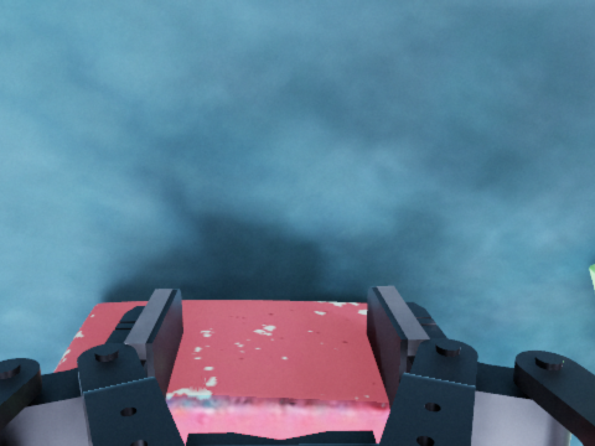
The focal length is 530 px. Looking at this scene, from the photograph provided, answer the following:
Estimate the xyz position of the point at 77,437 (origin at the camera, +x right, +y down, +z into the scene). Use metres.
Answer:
(-0.044, 0.044, 0.105)

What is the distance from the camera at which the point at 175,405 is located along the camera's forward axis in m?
0.130

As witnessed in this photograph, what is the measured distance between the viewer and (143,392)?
0.087m

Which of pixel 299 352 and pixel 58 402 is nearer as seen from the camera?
pixel 58 402

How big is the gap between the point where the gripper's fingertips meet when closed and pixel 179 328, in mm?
28

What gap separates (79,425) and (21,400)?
0.51 inches

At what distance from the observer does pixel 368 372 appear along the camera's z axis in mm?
143

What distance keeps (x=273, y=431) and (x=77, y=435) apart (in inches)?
1.94

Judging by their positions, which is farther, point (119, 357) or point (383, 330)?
point (383, 330)

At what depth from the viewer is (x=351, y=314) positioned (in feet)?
0.559

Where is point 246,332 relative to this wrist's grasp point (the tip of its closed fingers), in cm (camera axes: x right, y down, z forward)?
(-0.9, 0.4, 0.3)

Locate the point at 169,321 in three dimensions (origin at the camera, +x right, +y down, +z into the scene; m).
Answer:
(-0.033, 0.026, 0.136)

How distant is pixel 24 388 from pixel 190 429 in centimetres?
4.8

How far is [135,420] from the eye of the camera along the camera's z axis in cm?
8.0

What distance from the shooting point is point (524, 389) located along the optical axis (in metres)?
0.106

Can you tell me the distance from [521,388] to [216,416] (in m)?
0.071

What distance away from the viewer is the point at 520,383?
10.7 cm

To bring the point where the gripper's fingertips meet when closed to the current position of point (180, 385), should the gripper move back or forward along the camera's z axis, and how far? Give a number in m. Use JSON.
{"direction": "back", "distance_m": 0.020}

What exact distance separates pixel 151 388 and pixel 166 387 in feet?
0.151

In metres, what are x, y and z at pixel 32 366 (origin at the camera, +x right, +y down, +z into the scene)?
(-0.054, 0.029, 0.105)

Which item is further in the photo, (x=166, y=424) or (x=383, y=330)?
(x=383, y=330)

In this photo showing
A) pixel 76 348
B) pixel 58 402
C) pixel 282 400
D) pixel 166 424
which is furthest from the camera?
pixel 76 348

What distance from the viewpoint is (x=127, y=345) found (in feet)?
0.374

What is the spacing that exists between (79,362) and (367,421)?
0.071 meters

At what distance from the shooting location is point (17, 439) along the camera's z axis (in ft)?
0.328

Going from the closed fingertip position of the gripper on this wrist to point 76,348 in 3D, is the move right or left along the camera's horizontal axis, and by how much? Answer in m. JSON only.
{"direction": "left", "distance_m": 0.058}

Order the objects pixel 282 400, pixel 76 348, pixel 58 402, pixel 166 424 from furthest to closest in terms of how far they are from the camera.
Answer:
1. pixel 76 348
2. pixel 282 400
3. pixel 58 402
4. pixel 166 424
